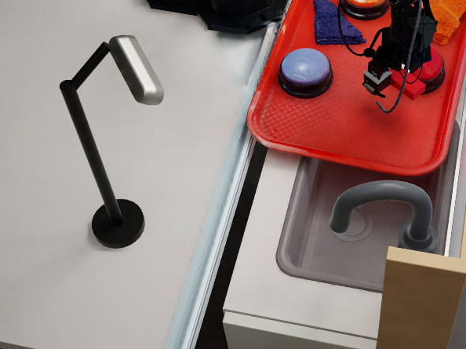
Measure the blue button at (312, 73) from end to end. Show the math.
True size ≈ 8.2 cm
Endpoints: (278, 73), (333, 73)
Size in the image = 333 - 278 = 55 px
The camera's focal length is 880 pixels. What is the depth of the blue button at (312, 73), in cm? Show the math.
Distance = focal length × true size / size in the image = 880 × 8.2 / 55 = 131.2 cm
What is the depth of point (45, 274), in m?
1.15
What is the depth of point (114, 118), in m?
1.30
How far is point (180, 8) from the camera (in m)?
1.41
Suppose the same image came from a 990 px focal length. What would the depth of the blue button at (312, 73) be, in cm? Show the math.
Distance = focal length × true size / size in the image = 990 × 8.2 / 55 = 147.6 cm
